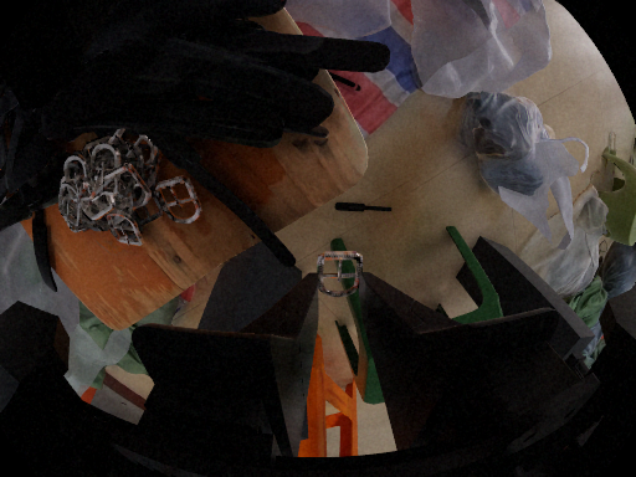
Find the depth of the plastic bag at column 526, row 181. Give it in centimeters. Number only.
Answer: 36.6
Guess how far the single black strap at column 343, row 205 is from the lens. Give it in centimeters. Number only.
Answer: 52.8
How far apart, point to point, are the plastic bag at column 526, row 181 and the single black strap at column 343, row 205, in centimeters? Number only.
Answer: 38.4
Can you tell me which is farther away, the small silver metal buckle at column 359, row 256 or pixel column 560, row 237?
Answer: pixel column 560, row 237
Which is closer: pixel column 451, row 314, pixel column 493, row 334?
Answer: pixel column 493, row 334
